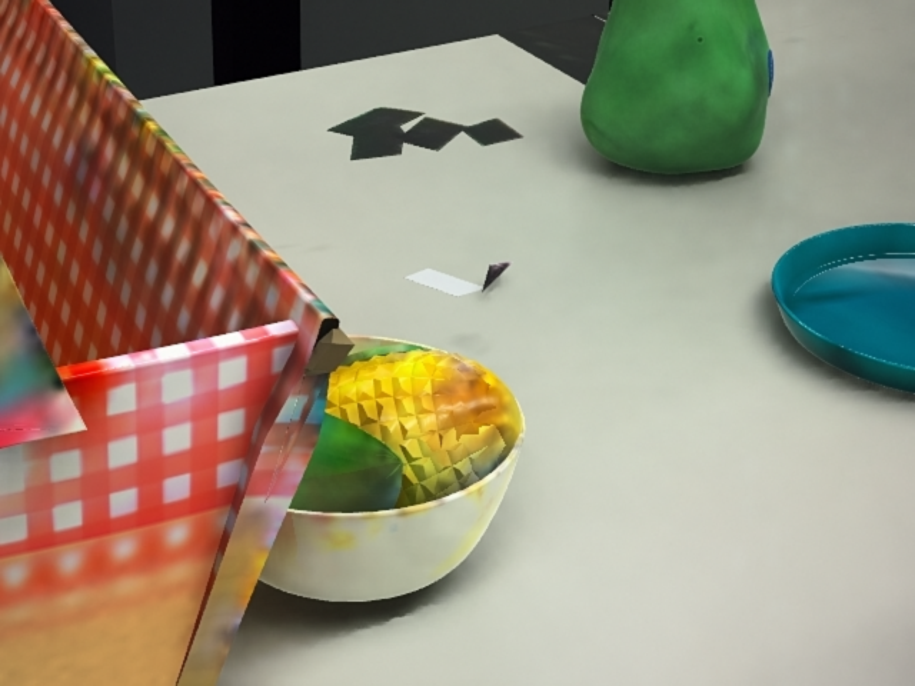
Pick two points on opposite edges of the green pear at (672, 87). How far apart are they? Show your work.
Physical size ≈ 6.4 cm
Opposite edges: (585, 87), (771, 87)
Size in the image = 771 - 585 = 186 px
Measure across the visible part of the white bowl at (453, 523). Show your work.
Physical size ≈ 5.8 cm
Opposite edges: (273, 586), (511, 476)
Size in the image = √((511 - 273)² + (586 - 476)²) = 262 px
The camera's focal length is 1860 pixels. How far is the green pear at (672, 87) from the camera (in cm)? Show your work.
Distance = focal length × physical size / size in the image = 1860 × 6.4 / 186 = 64.0 cm
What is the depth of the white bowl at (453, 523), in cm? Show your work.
Distance = focal length × physical size / size in the image = 1860 × 5.8 / 262 = 41.2 cm
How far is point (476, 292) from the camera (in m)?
0.571
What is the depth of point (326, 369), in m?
0.337
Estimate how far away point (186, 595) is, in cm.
36.6
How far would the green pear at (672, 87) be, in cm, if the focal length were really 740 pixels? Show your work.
Distance = focal length × physical size / size in the image = 740 × 6.4 / 186 = 25.5 cm
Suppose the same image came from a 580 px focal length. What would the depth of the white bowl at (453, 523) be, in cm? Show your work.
Distance = focal length × physical size / size in the image = 580 × 5.8 / 262 = 12.8 cm
